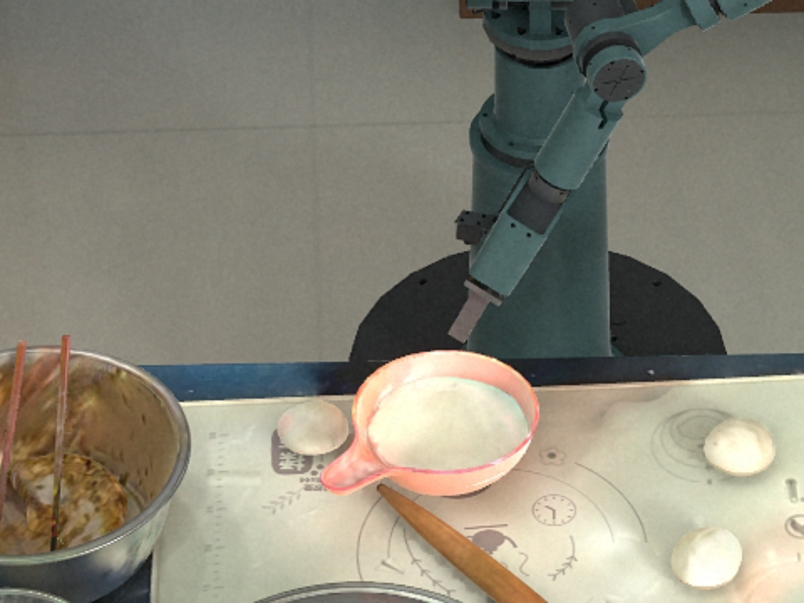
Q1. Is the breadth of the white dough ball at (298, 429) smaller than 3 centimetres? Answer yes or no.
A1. no

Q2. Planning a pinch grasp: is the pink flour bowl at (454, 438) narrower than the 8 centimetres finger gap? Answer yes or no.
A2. no

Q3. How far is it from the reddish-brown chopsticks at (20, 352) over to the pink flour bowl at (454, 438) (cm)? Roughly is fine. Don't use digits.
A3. forty centimetres

